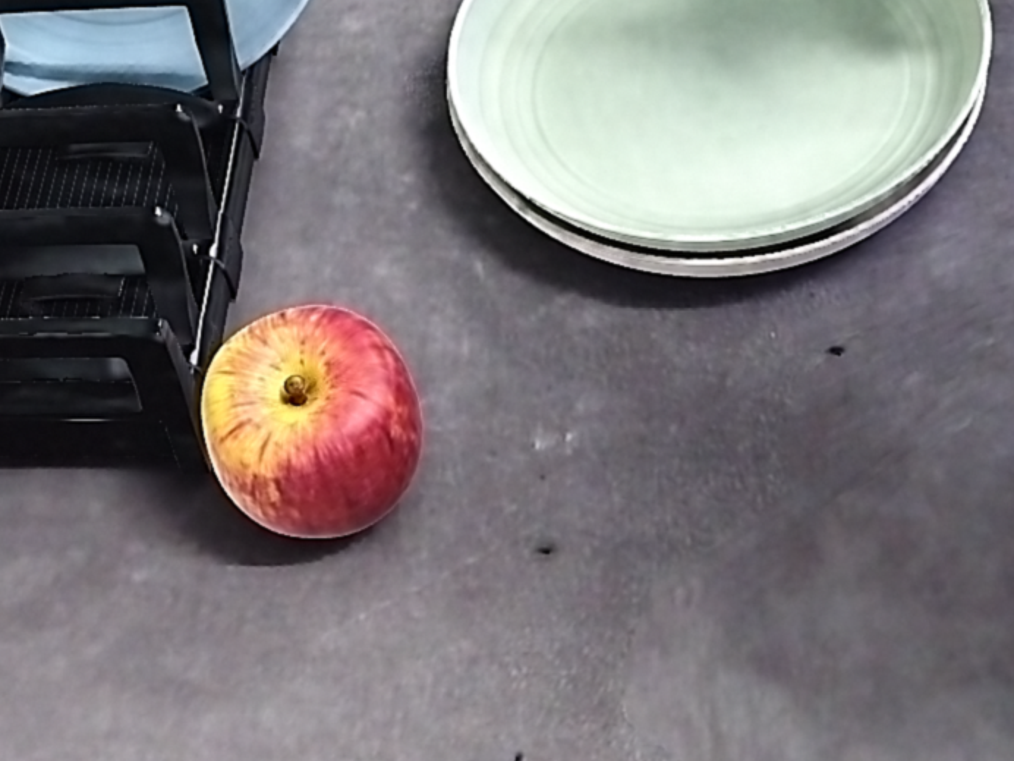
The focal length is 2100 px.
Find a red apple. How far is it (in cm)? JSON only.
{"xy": [305, 465], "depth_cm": 64.4}
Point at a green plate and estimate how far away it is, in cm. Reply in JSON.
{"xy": [772, 112], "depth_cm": 76.7}
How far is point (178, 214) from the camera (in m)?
0.788
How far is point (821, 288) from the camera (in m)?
0.732
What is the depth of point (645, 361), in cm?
72.2
